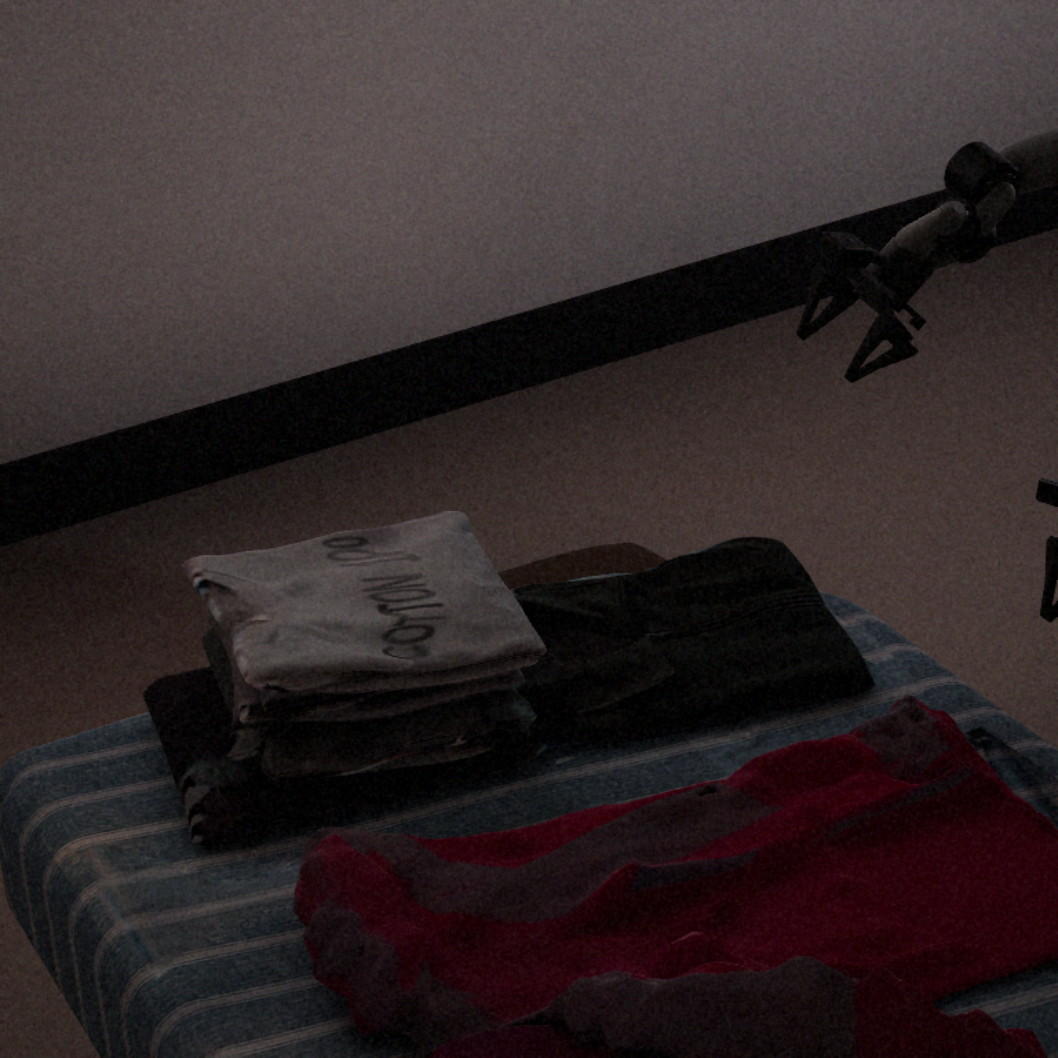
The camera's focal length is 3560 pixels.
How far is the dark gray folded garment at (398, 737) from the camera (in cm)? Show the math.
Actual size: about 26.5 cm
Edge pixels: (257, 764), (534, 712)
Size in the image = sqrt((534 - 257)^2 + (764 - 712)^2) = 282 px
Distance = focal length * actual size / size in the image = 3560 * 26.5 / 282 = 334.5 cm
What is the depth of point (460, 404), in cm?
512.3
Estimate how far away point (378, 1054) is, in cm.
296.6
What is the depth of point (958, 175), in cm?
376.2
